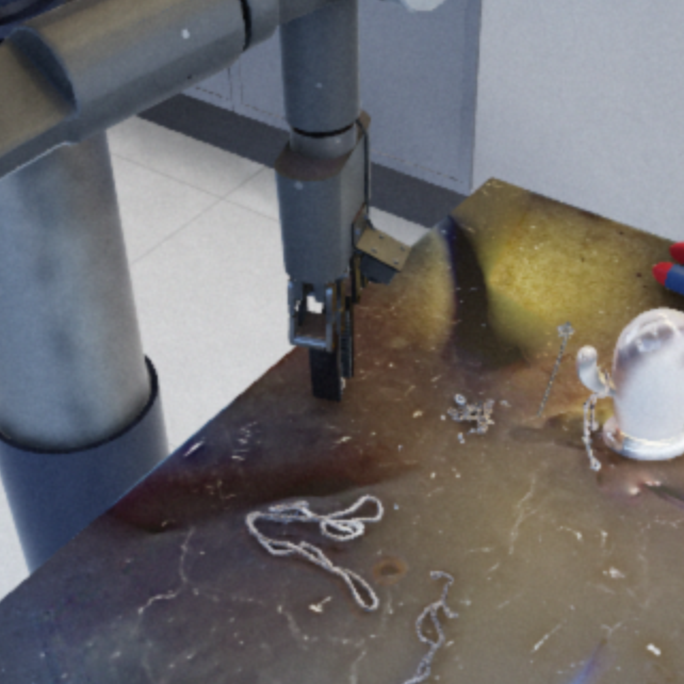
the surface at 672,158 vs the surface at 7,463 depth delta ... 99 centimeters.
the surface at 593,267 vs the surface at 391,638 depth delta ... 29 centimeters.
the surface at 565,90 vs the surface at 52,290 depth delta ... 119 centimeters.
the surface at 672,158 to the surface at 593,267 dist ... 121 centimeters.
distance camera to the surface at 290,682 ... 76 centimeters.
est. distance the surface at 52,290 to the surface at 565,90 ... 140 centimeters.
